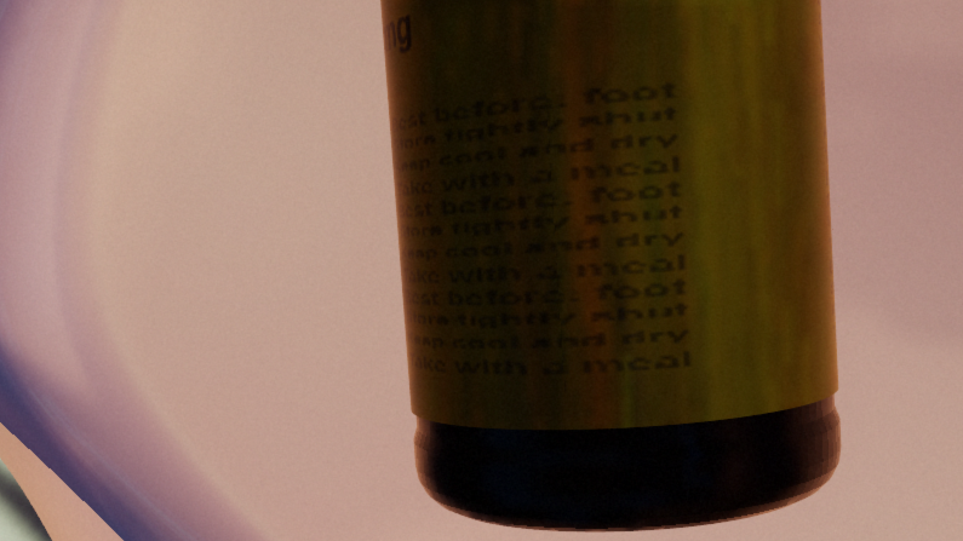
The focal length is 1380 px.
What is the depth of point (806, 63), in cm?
14.2
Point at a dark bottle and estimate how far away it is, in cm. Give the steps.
Pixel: (569, 228)
Opposite edges: (400, 270), (832, 250)
Size in the image = √((832 - 400)² + (270 - 250)²) = 432 px
Real size ≈ 4.6 cm
Distance = focal length × real size / size in the image = 1380 × 4.6 / 432 = 14.7 cm
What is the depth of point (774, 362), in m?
0.140
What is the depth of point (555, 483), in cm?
14.0
